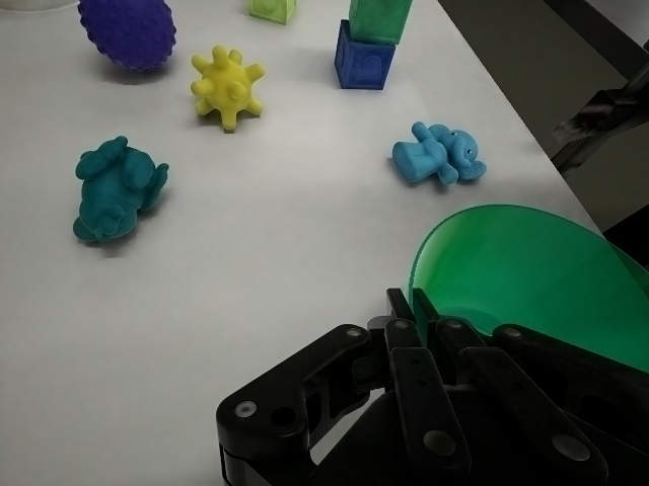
Depth comparison between the blue block at (367, 58) and the light blue toy at (462, 149): which is farther?
blue block
Depth comparison between the yellow spiky toy at (227, 88) and the surface at (411, 354): which is farther?
yellow spiky toy at (227, 88)
Depth comparison between the surface at (379, 258) and the surface at (358, 341): which is farther?
surface at (379, 258)
Depth comparison between the surface at (43, 476) and the surface at (64, 9): which is farther?
surface at (64, 9)
Depth comparison between the surface at (343, 228) and the surface at (625, 183): which is farther?
surface at (625, 183)
Estimate the real-world distance between the blue block at (367, 58) and the yellow spiky toy at (227, 88). [cm] Number only.
16.5
